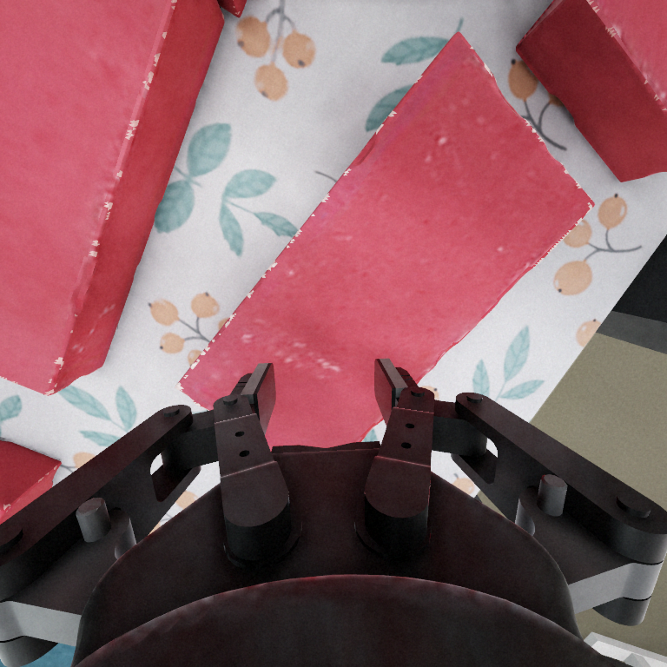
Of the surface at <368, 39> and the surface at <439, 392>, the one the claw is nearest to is the surface at <439, 392>.
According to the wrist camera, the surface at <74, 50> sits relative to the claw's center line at 0.150 meters up.
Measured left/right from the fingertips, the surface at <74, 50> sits 0.111 meters to the left.
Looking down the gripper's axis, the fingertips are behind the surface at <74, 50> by 0.028 meters.
